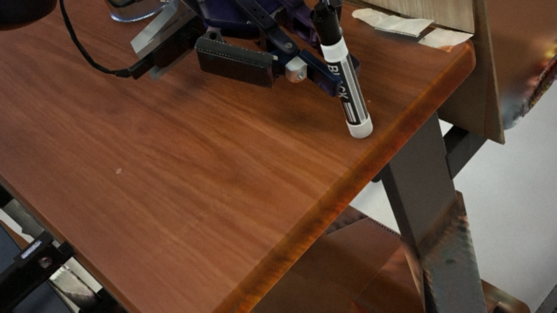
The distance between the lens and the marker at 357,106 is 48.8 cm.
The spot at 422,98 is at a depth of 52.2 cm.
The camera's distance to the spot at 392,248 comes out to 126.4 cm.
The image puts the spot at 323,105 at a depth of 55.3 cm.
Of the spot at 267,227 and the spot at 360,6, the shallower in depth is the spot at 267,227.
The estimated depth of the spot at 7,166 from the camera is 64.9 cm.
